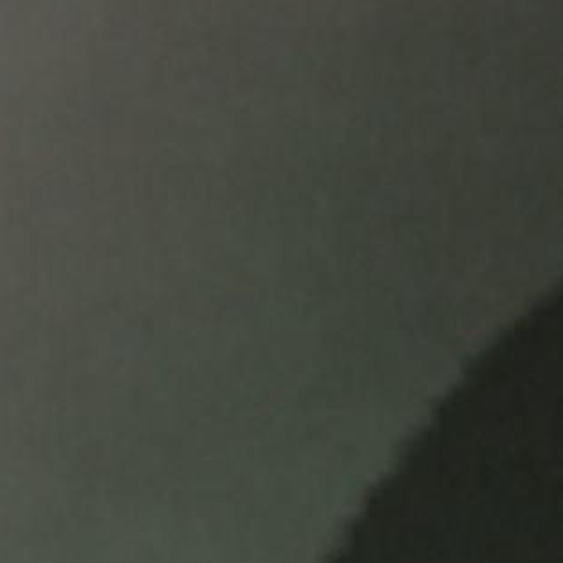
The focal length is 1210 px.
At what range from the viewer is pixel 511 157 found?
0.589 m

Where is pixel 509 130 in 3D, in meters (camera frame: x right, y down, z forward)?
(0.113, -0.075, 0.596)

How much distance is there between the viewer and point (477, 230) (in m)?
0.572

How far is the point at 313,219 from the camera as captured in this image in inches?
22.53

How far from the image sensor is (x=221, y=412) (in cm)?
53.1

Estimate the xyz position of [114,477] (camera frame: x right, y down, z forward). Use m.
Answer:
(-0.071, 0.083, 0.518)

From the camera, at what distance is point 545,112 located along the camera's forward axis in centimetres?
60.1

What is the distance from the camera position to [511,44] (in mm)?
618

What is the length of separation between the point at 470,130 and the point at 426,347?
118 millimetres

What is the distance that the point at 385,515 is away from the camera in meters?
0.513

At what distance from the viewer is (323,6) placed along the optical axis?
2.052 feet

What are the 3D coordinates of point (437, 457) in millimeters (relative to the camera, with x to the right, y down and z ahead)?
(68, 76, 524)

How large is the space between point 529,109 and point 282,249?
14.7 centimetres

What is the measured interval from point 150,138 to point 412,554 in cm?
23.4

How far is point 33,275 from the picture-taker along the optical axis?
557 millimetres
